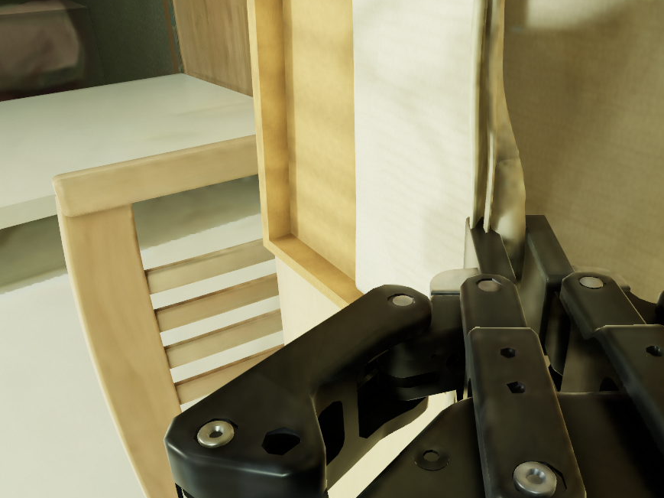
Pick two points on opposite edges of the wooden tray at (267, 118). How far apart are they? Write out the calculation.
Physical span ≈ 1.8 cm
Opposite edges: (255, 119), (286, 118)
Span in pixels = √((286 - 255)² + (119 - 118)²) = 31 px
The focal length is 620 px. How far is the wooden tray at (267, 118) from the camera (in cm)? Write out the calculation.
Distance = focal length · physical span / span in pixels = 620 · 1.8 / 31 = 36.0 cm
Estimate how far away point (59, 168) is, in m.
1.39
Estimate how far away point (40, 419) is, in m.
1.00
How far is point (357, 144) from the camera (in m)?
0.32
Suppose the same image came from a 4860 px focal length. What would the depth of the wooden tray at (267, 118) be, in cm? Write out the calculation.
Distance = focal length · physical span / span in pixels = 4860 · 1.8 / 31 = 282.2 cm
